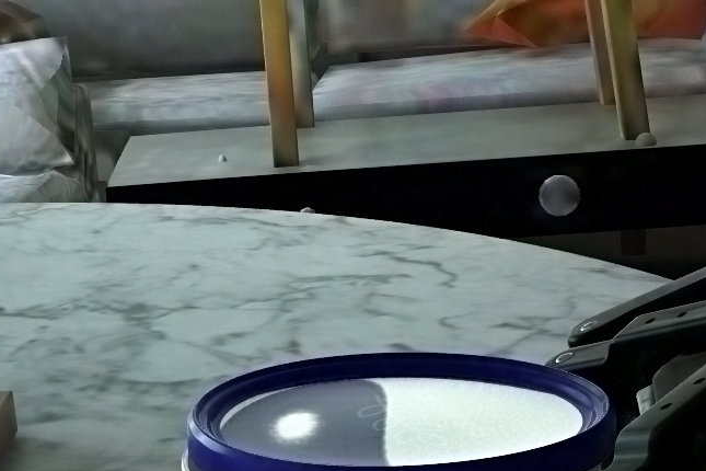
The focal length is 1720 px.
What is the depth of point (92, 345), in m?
0.67
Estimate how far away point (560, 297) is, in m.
0.68
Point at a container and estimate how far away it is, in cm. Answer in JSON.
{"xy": [315, 440], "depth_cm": 33.8}
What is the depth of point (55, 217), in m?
0.91
